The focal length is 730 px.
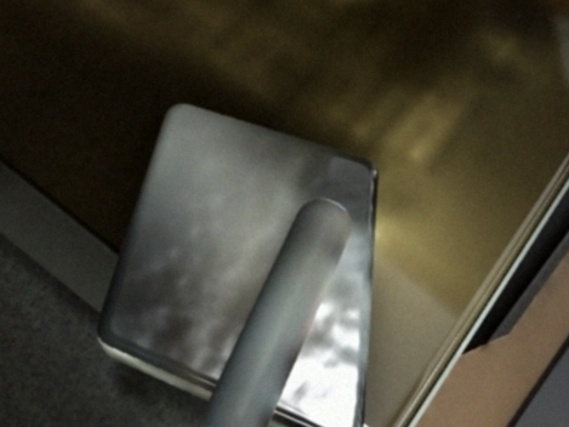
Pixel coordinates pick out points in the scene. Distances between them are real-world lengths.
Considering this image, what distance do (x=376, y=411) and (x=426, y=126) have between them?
6.5 cm

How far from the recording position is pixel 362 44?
0.174m

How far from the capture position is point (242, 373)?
126 millimetres

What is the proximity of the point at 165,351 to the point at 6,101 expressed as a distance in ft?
0.222

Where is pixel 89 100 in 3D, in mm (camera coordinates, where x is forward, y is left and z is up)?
(165, 42, 25)

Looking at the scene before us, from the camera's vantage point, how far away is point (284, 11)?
17.5 centimetres

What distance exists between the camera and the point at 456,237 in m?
0.161

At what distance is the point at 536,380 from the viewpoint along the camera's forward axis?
14.8 cm

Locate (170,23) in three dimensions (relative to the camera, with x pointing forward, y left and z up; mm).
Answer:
(172, 26, 45)

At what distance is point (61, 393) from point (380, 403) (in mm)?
331

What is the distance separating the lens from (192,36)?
0.171 m

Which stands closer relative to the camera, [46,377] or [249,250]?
[249,250]

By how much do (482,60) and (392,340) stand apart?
7.4 cm

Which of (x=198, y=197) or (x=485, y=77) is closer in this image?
(x=198, y=197)

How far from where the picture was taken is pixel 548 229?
38.4 cm

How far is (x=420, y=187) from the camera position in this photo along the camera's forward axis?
164 millimetres
